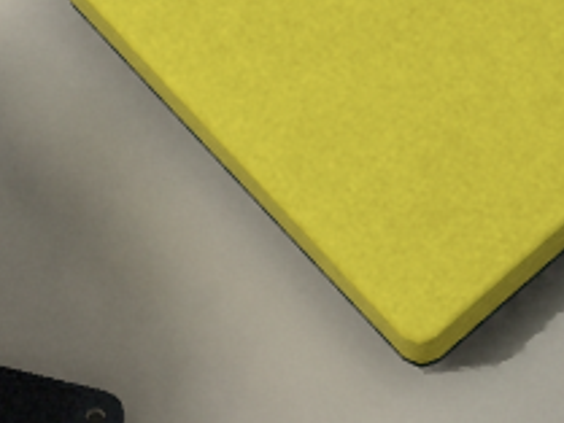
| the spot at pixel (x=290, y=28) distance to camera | 1.31 metres. |
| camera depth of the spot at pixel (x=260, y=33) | 1.31 metres. |
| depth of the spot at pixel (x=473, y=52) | 1.31 metres. |
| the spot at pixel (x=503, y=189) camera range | 1.30 metres. |
